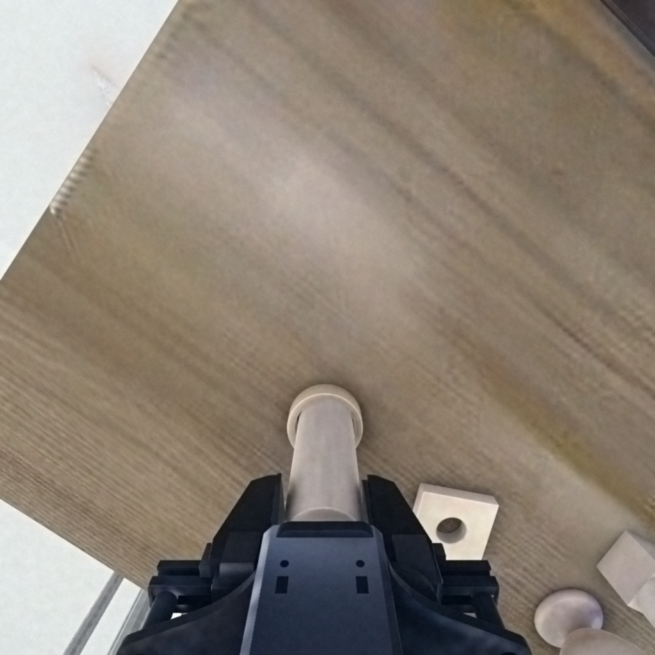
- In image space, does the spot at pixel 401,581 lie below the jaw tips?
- yes
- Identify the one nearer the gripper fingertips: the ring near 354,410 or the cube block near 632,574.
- the ring
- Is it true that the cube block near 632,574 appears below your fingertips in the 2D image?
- yes
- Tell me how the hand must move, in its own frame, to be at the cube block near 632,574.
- 6.9 inches to the right; 3.6 inches down; 2.3 inches forward
